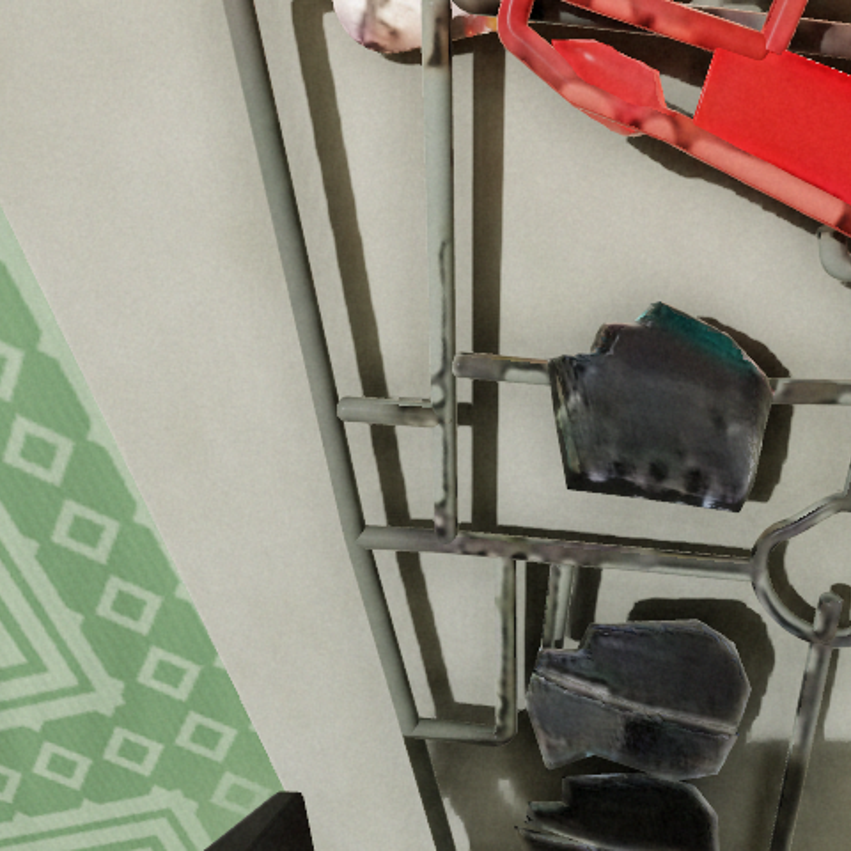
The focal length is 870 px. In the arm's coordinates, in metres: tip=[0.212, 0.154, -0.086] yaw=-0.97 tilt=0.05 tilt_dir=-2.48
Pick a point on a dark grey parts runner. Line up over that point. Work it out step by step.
Dark grey parts runner: pixel (671, 710)
Going straight down, the gripper lands at: (638, 756)
Error right in the image ≈ 0.004 m
Error up in the image ≈ 0.008 m
Image right, in the arm's axes = (cos(yaw), sin(yaw)) = (cos(-0.97), sin(-0.97)) = (0.565, -0.825)
Image up, in the arm's axes = (-sin(yaw), cos(yaw)) = (0.825, 0.565)
Move = error right × image right + error up × image up = 0.004 × (0.565, -0.825) + 0.008 × (0.825, 0.565) = (0.009, 0.001) m
Goal = tip + move = (0.212, 0.154) + (0.009, 0.001) = (0.221, 0.155) m
Length of the move = √(0.009² + 0.001²) = 0.009 m
Lined up before moving (within 0.02 m)? 0.009 < 0.02, so yes
